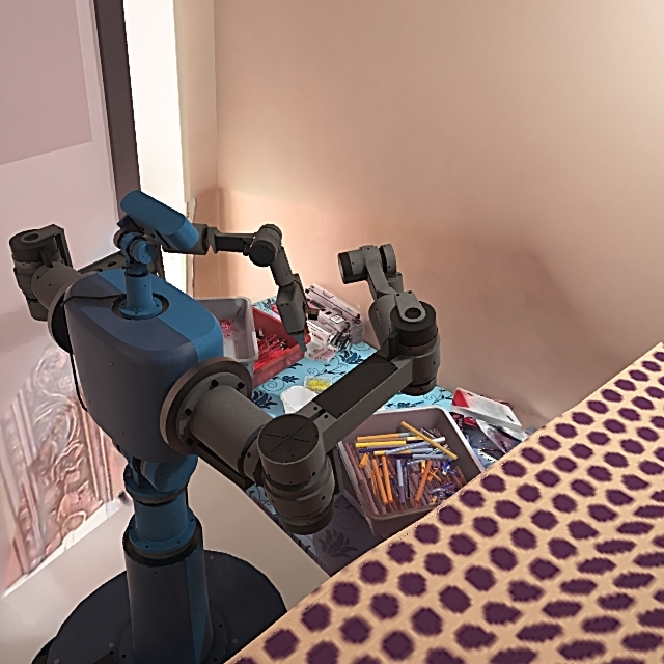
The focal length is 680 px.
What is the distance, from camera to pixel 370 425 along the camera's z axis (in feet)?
4.687

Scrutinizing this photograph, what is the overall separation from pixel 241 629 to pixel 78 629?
387mm

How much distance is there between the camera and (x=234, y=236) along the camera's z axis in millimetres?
1510

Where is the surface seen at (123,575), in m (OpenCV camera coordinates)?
(-0.539, 0.630, 1.756)

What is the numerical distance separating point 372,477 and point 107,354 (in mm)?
558

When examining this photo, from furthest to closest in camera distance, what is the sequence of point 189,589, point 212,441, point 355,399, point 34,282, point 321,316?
1. point 321,316
2. point 189,589
3. point 34,282
4. point 212,441
5. point 355,399

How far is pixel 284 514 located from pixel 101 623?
0.979 meters

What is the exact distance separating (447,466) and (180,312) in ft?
2.007

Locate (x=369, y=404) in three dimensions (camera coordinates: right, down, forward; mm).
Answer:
(52, 100, 936)

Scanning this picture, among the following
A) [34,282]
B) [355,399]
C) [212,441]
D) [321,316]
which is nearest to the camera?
[355,399]

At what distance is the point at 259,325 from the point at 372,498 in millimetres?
745

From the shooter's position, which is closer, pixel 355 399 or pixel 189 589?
pixel 355 399

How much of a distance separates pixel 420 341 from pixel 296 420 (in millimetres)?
207

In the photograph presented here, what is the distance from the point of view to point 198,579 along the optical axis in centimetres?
143.3

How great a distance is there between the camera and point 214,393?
1018 millimetres

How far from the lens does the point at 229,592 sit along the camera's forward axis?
1.732 meters

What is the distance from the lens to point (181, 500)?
132.7 centimetres

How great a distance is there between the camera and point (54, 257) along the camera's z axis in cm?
135.0

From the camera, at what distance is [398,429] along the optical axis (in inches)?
57.01

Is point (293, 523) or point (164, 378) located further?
point (164, 378)

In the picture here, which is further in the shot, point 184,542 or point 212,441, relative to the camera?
point 184,542

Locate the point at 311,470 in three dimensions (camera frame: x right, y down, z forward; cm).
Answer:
(-2.6, 17.9, 87.8)

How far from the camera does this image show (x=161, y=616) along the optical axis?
4.658 feet
